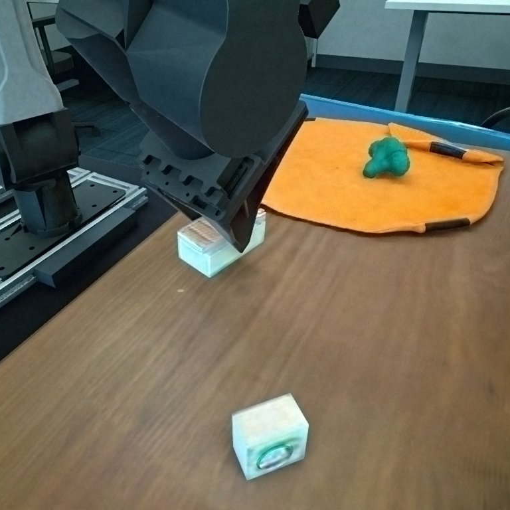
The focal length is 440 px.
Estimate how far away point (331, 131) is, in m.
0.628
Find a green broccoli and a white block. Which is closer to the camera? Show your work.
Green broccoli: at (383, 157), depth ≈ 50.0 cm
White block: at (277, 443), depth ≈ 23.2 cm
Depths: 23.2 < 50.0
Answer: white block
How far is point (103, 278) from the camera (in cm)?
39.1
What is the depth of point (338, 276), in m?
0.380
